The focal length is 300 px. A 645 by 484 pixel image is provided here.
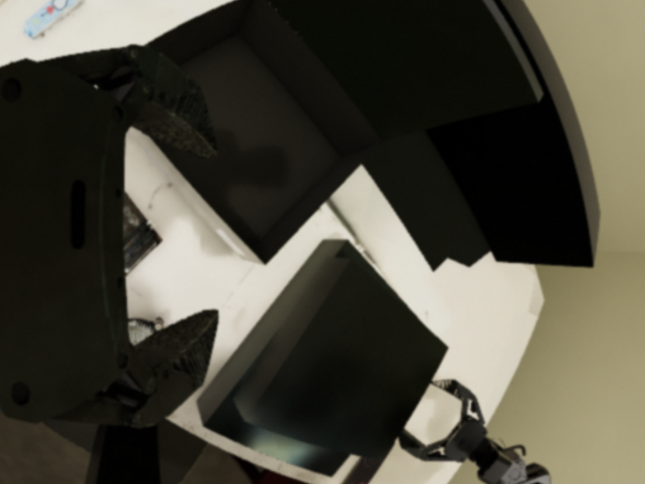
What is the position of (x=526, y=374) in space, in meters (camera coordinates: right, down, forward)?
(0.934, 0.608, 1.036)

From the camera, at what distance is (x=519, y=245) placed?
2.104 feet

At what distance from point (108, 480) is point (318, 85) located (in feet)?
2.616

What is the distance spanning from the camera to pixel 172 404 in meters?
0.104

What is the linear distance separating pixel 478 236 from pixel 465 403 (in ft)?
1.446

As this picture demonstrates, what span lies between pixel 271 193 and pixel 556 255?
0.673 metres

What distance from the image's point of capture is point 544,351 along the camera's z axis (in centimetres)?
104.4

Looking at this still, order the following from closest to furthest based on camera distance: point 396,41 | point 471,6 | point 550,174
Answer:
point 471,6 → point 396,41 → point 550,174

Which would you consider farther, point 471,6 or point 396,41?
point 396,41

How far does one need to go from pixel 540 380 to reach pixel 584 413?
282mm

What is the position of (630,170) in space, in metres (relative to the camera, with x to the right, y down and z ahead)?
(1.306, -0.307, 0.736)

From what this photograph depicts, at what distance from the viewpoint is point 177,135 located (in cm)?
13.4

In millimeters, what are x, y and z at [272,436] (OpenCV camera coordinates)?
(-74, 282, 361)

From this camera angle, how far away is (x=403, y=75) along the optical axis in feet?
0.911

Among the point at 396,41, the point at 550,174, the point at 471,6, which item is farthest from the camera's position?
the point at 550,174

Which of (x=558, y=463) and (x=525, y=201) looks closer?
(x=525, y=201)

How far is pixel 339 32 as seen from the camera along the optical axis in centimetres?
28.6

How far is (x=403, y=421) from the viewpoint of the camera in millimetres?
408

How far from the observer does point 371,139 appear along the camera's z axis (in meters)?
0.410

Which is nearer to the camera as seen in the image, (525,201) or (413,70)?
(413,70)

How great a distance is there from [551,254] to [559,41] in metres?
0.821

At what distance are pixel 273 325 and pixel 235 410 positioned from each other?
0.428 ft

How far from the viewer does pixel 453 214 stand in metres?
0.649
